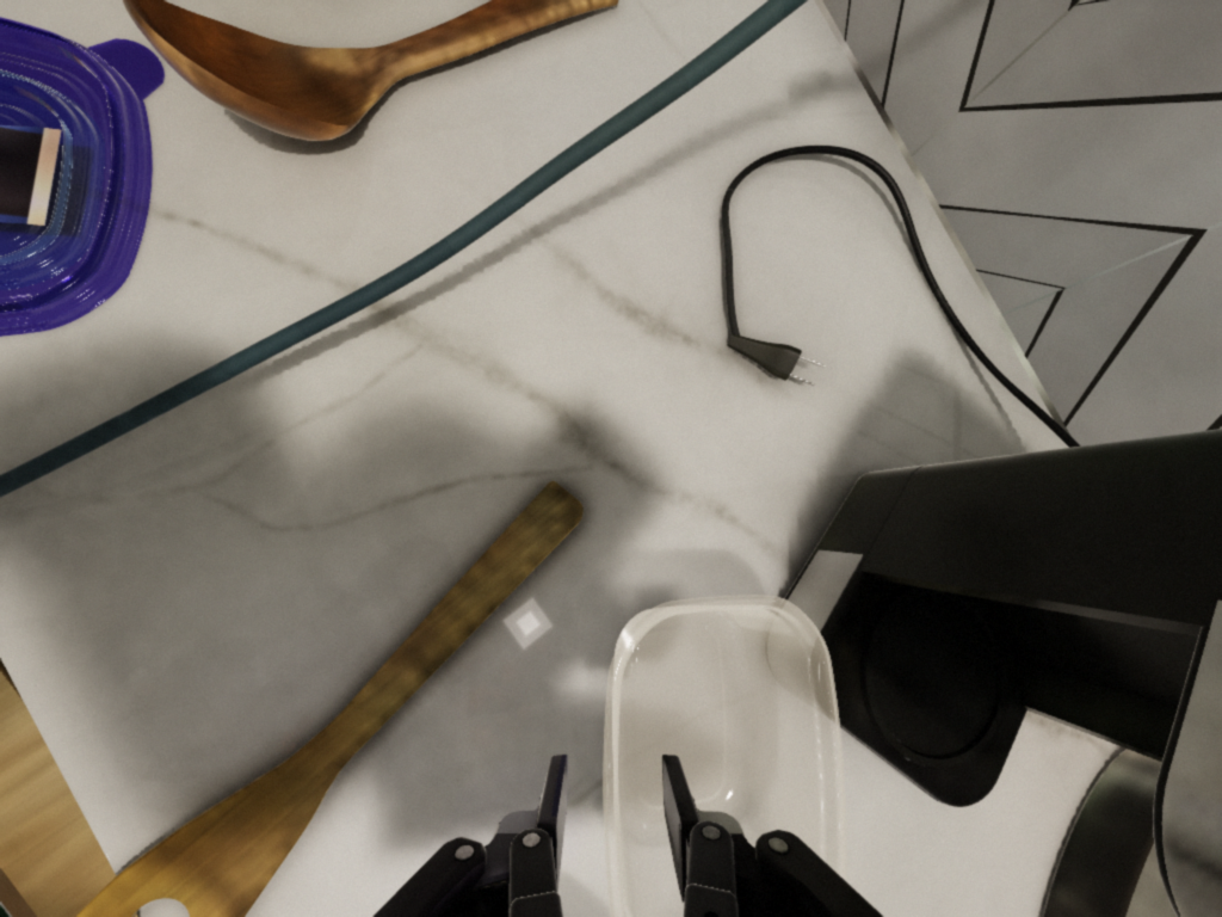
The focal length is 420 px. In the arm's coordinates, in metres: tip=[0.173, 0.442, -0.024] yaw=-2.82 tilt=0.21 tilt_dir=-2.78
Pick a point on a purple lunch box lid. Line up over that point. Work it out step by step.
Purple lunch box lid: at (116, 72)
Where the gripper would land: (612, 764)
Offset right in the picture ≈ -0.261 m
Offset up in the picture ≈ 0.338 m
Picture right, in the arm's axes = (cos(yaw), sin(yaw)) = (cos(-2.82), sin(-2.82)) = (-0.949, -0.316)
Picture up, in the arm's axes = (-sin(yaw), cos(yaw)) = (0.316, -0.949)
Move = offset right * picture right + offset up * picture up = -0.261 * (-0.949, -0.316) + 0.338 * (0.316, -0.949) = (0.354, -0.238) m
Target = tip + move = (0.173, 0.442) + (0.354, -0.238) = (0.527, 0.204) m
Distance to move = sqrt(0.354^2 + (-0.238)^2) = 0.427 m
Lined up to begin with (within 0.02 m)? 0.427 >= 0.02, so no
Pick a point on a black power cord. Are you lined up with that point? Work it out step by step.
Black power cord: at (776, 357)
Where the gripper would land: (612, 764)
Offset right in the picture ≈ 0.120 m
Offset up in the picture ≈ 0.206 m
Picture right, in the arm's axes = (cos(yaw), sin(yaw)) = (cos(-2.82), sin(-2.82)) = (-0.949, -0.316)
Picture up, in the arm's axes = (-sin(yaw), cos(yaw)) = (0.316, -0.949)
Move = offset right * picture right + offset up * picture up = 0.120 * (-0.949, -0.316) + 0.206 * (0.316, -0.949) = (-0.049, -0.233) m
Target = tip + move = (0.173, 0.442) + (-0.049, -0.233) = (0.124, 0.209) m
Distance to move = sqrt((-0.049)^2 + (-0.233)^2) = 0.238 m
Lined up (within 0.02 m)? 0.238 >= 0.02, so no
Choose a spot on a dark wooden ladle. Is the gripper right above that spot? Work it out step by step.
Dark wooden ladle: at (218, 50)
Where the gripper would land: (612, 764)
Offset right in the picture ≈ -0.201 m
Offset up in the picture ≈ 0.340 m
Picture right, in the arm's axes = (cos(yaw), sin(yaw)) = (cos(-2.82), sin(-2.82)) = (-0.949, -0.316)
Picture up, in the arm's axes = (-sin(yaw), cos(yaw)) = (0.316, -0.949)
Move = offset right * picture right + offset up * picture up = -0.201 * (-0.949, -0.316) + 0.340 * (0.316, -0.949) = (0.298, -0.259) m
Target = tip + move = (0.173, 0.442) + (0.298, -0.259) = (0.471, 0.183) m
Distance to move = sqrt(0.298^2 + (-0.259)^2) = 0.395 m
Lined up (within 0.02 m)? 0.395 >= 0.02, so no
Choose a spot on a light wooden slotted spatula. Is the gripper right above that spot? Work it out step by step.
Light wooden slotted spatula: at (214, 845)
Where the gripper would land: (612, 764)
Offset right in the picture ≈ -0.171 m
Offset up in the picture ≈ -0.045 m
Picture right, in the arm's axes = (cos(yaw), sin(yaw)) = (cos(-2.82), sin(-2.82)) = (-0.949, -0.316)
Picture up, in the arm's axes = (-sin(yaw), cos(yaw)) = (0.316, -0.949)
Move = offset right * picture right + offset up * picture up = -0.171 * (-0.949, -0.316) + (-0.045) * (0.316, -0.949) = (0.148, 0.097) m
Target = tip + move = (0.173, 0.442) + (0.148, 0.097) = (0.321, 0.539) m
Distance to move = sqrt(0.148^2 + 0.097^2) = 0.177 m
Lined up (within 0.02 m)? 0.177 >= 0.02, so no
